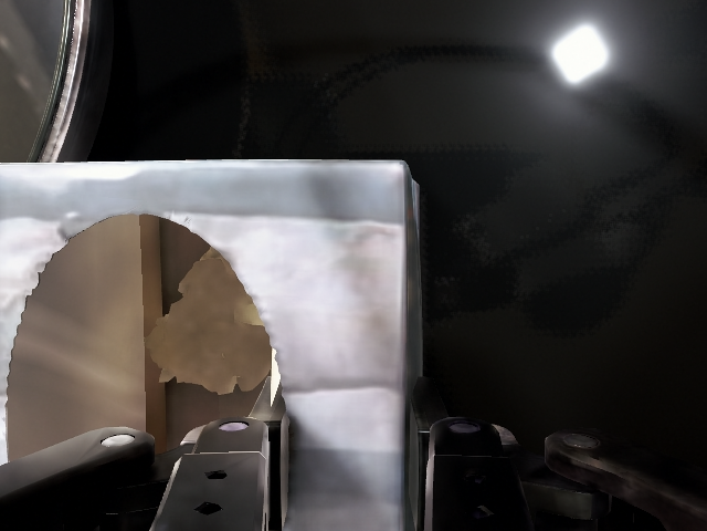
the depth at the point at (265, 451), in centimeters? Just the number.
9.7

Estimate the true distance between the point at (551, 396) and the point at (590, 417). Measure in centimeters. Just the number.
1.7

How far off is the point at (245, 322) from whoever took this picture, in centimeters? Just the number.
22.3

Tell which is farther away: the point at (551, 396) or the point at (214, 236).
point at (551, 396)

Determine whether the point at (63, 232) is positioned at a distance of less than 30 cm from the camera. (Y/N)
Y

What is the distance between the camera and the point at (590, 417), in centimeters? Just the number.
24.8

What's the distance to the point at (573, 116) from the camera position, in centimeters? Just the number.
23.8

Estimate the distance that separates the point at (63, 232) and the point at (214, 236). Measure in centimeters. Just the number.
3.3

